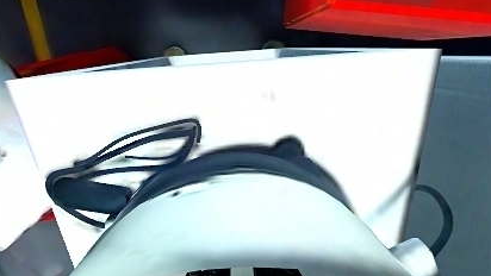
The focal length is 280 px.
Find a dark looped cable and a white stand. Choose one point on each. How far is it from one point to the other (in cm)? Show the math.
Dark looped cable: at (99, 196), depth ≈ 24.5 cm
White stand: at (375, 138), depth ≈ 25.4 cm
Offset across the image ≈ 24.8 cm
Depth offset = 25.4 - 24.5 = 0.9 cm
Total distance = sqrt(offset across the image^2 + depth offset^2) = sqrt(24.8^2 + 0.9^2) = 24.8 cm
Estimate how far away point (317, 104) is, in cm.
24.0
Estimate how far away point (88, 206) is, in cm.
24.8
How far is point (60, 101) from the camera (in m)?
0.233
